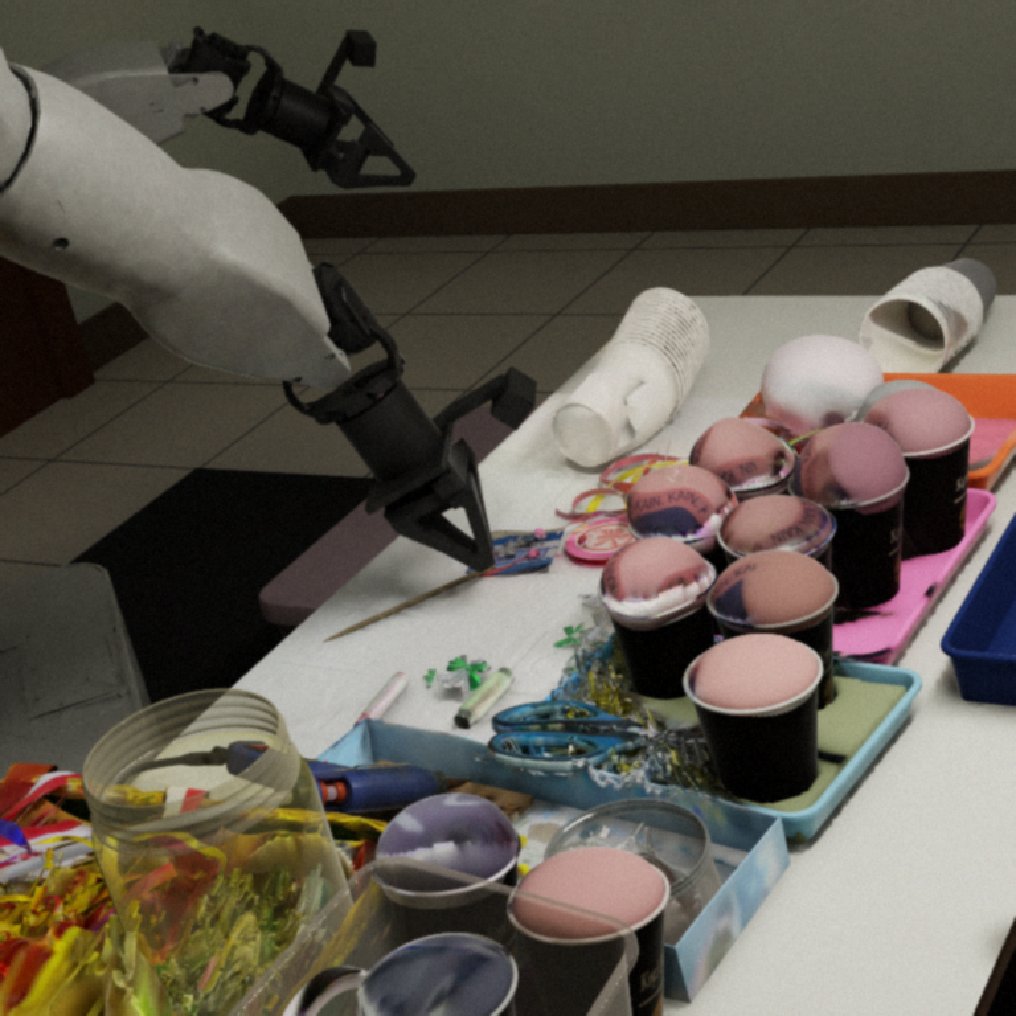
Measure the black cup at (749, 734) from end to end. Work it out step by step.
Actual size ≈ 9.6 cm
Opposite edges: (746, 800), (755, 633)
Apparent size = √((755 - 746)² + (800 - 633)²) = 167 px
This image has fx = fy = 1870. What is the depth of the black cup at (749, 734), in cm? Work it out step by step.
Distance = focal length · actual size / apparent size = 1870 · 9.6 / 167 = 107.5 cm
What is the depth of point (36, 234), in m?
1.054
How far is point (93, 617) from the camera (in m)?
1.831
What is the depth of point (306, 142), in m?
1.875
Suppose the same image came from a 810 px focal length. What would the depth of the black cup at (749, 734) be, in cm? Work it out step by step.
Distance = focal length · actual size / apparent size = 810 · 9.6 / 167 = 46.6 cm
